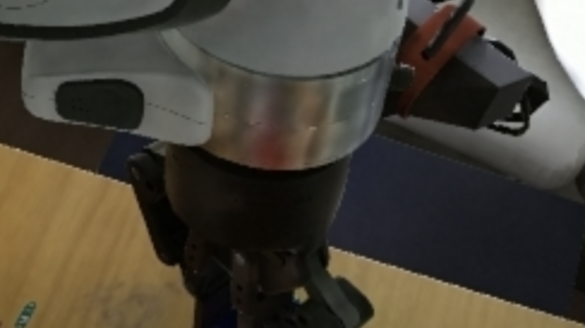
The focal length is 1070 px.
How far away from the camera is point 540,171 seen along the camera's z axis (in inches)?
58.85

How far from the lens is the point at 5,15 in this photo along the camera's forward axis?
0.999ft

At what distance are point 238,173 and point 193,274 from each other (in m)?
0.124

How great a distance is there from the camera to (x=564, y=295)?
1302 mm

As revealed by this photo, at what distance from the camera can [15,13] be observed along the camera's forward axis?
0.997ft

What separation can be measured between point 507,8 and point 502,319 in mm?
881

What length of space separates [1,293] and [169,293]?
10.6 centimetres

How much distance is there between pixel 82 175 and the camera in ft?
2.463

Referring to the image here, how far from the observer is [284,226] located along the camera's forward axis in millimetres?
419

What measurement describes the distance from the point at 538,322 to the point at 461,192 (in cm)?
63.2

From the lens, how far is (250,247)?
427 mm

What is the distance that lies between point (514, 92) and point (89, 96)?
0.174 m

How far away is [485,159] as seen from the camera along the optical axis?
1.538m

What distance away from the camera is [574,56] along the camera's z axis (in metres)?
1.435

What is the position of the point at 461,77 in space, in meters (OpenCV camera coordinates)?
(0.068, -0.035, 0.428)

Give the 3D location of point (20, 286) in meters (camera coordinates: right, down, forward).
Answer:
(-0.175, 0.079, 0.708)

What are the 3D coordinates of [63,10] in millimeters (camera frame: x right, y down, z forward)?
(-63, -42, 304)
